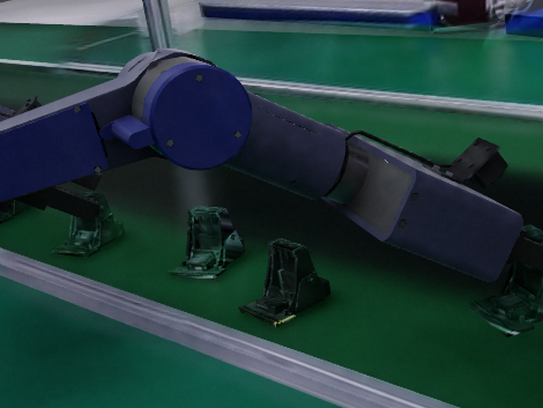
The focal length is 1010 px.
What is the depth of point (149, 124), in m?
0.50
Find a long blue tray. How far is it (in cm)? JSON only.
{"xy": [303, 2], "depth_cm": 241.1}
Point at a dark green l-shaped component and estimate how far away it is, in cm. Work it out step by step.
Position in the image: (221, 240)
Edges: (204, 278), (212, 207)
Size in pixels = √((212 - 204)² + (278 - 207)²) = 71 px
True size ≈ 7.3 cm
Distance = focal length · true size / size in pixels = 1010 · 7.3 / 71 = 103.8 cm
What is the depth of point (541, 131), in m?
1.30
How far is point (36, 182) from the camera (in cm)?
52.1
